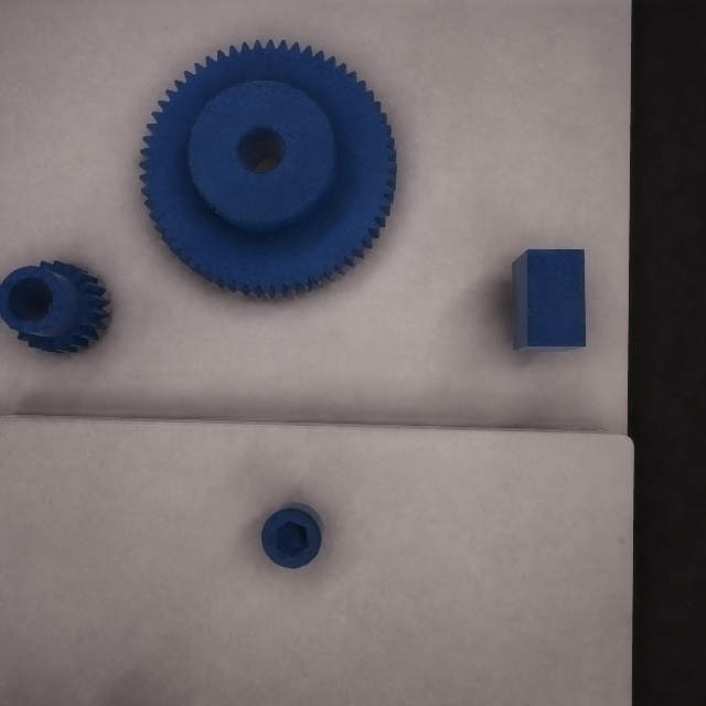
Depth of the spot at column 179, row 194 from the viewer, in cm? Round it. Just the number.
18
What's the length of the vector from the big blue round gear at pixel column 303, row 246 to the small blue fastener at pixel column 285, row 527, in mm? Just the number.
66
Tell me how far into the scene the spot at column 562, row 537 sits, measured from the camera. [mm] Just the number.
165
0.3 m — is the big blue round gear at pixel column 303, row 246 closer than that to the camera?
yep
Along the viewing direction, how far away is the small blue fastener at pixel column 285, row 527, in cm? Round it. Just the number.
16
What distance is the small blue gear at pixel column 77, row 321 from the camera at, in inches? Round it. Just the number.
7
